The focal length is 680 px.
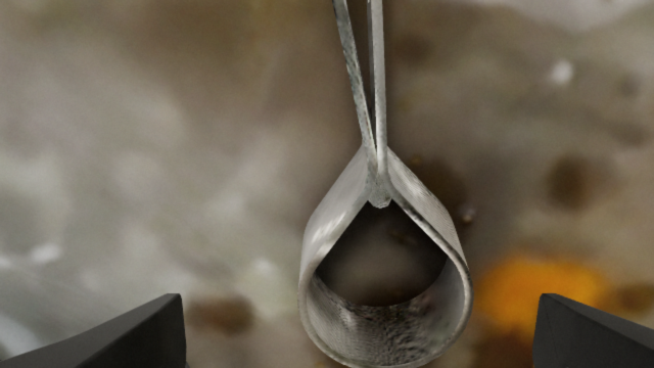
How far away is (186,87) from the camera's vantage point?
0.493 feet

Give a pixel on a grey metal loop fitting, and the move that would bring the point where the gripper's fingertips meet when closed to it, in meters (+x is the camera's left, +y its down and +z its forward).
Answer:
[431,319], offset (-0.018, 0.005, 0.031)

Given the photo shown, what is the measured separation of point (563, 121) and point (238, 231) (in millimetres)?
80

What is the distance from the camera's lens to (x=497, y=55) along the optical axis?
0.147 meters

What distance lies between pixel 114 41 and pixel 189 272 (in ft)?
0.192

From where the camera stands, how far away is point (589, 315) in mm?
105

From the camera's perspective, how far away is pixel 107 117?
0.153 metres

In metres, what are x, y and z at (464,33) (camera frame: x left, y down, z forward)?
(-0.029, -0.032, 0.145)

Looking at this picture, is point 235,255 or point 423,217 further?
point 235,255

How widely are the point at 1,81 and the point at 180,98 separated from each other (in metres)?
0.039

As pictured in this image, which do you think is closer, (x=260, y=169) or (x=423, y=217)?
(x=423, y=217)

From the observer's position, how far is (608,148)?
0.510ft

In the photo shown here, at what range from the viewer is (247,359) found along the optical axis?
0.180m

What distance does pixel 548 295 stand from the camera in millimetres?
121

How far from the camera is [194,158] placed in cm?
15.7

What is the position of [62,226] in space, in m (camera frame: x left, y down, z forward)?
(0.064, 0.010, 0.164)

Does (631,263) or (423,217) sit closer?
(423,217)

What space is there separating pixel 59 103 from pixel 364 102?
0.071 meters
